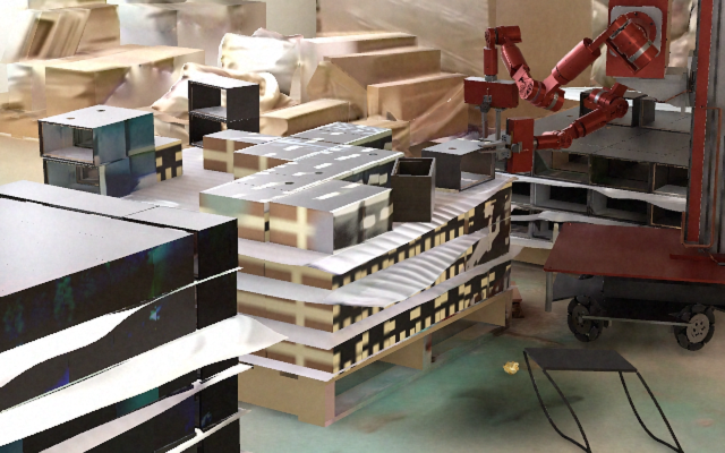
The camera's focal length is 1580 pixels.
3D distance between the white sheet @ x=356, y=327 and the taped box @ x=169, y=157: 3.2ft
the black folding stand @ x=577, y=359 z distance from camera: 13.1ft
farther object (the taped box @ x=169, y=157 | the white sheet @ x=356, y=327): The taped box
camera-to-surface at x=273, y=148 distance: 15.3ft
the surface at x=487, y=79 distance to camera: 15.4ft
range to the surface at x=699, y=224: 15.5ft
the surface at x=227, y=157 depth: 15.8ft
